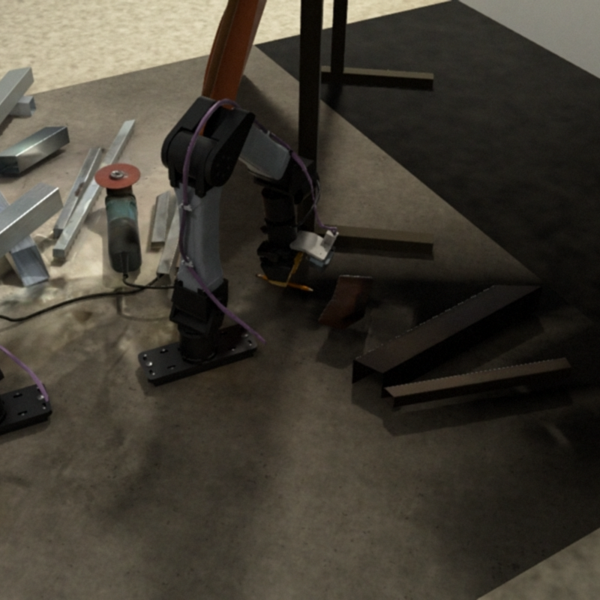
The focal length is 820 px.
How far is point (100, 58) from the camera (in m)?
2.34
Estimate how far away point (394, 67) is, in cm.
232.2
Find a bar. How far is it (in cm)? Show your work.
Position in the image: (516, 372)
Edges: (383, 398), (571, 367)
Size in pixels = √((571 − 383)² + (398 − 367)²) = 191 px
True size ≈ 32.1 cm
Distance from the camera = focal length × true size / size in pixels = 820 × 32.1 / 191 = 137.8 cm
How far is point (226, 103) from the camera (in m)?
1.19
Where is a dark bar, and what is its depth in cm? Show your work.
Position in the image: (441, 338)
Edges: (436, 315), (458, 355)
Size in pixels = √((458 − 436)² + (355 − 315)²) = 46 px
True size ≈ 8.0 cm
Distance from the camera = focal length × true size / size in pixels = 820 × 8.0 / 46 = 142.6 cm
